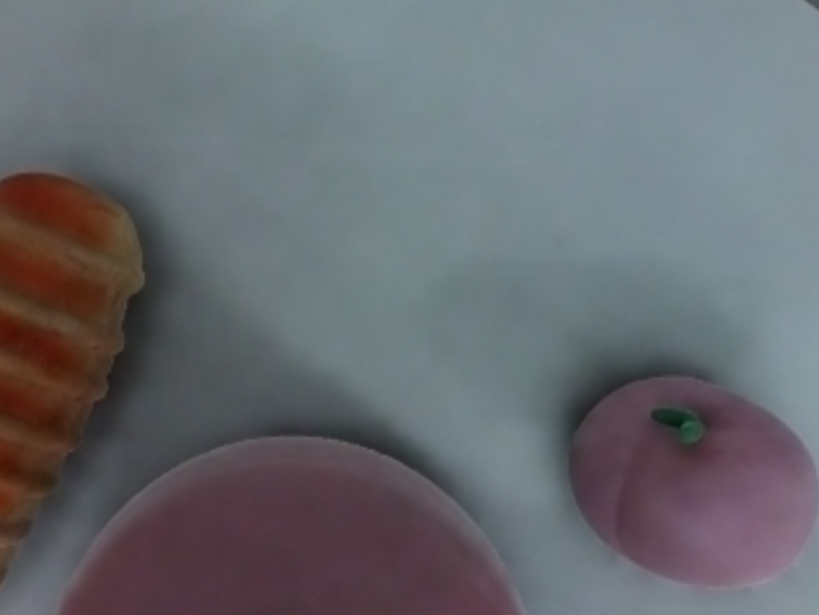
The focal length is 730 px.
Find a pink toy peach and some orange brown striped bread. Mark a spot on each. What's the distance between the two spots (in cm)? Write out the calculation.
Pink toy peach: pixel (667, 484), depth ~ 20.4 cm
Orange brown striped bread: pixel (29, 381), depth ~ 21.1 cm
Offset in the image plane ~ 18.2 cm
Depth offset = 21.1 - 20.4 = 0.7 cm
Straight-line distance = sqrt(offset in the image plane**2 + depth offset**2) = sqrt(18.2**2 + 0.7**2) = 18.2 cm
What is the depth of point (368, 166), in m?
0.264
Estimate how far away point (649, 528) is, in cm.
20.7
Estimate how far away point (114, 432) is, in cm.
24.9
